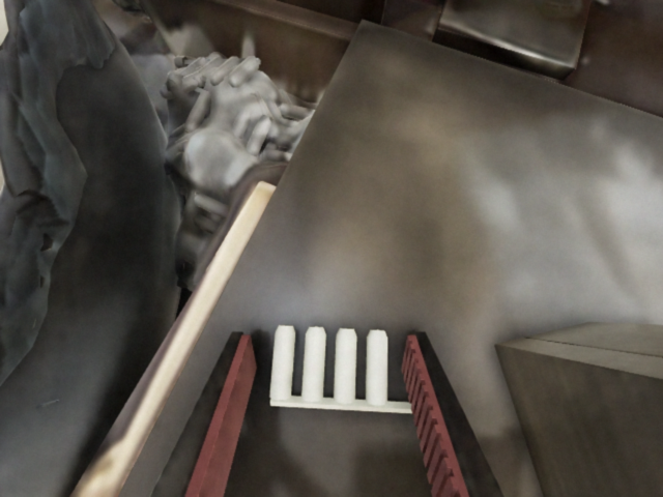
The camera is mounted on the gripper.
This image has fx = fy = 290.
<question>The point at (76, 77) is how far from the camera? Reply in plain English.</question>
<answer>Looks like 12 cm.</answer>
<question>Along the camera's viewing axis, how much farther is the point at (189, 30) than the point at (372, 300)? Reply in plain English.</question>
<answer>My estimate is 7 cm.</answer>
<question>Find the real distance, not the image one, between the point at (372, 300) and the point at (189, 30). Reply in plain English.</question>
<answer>The distance is about 22 cm.</answer>
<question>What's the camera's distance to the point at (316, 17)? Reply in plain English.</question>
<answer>17 cm.</answer>
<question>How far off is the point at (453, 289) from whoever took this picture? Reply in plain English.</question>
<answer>Somewhere near 13 cm.</answer>
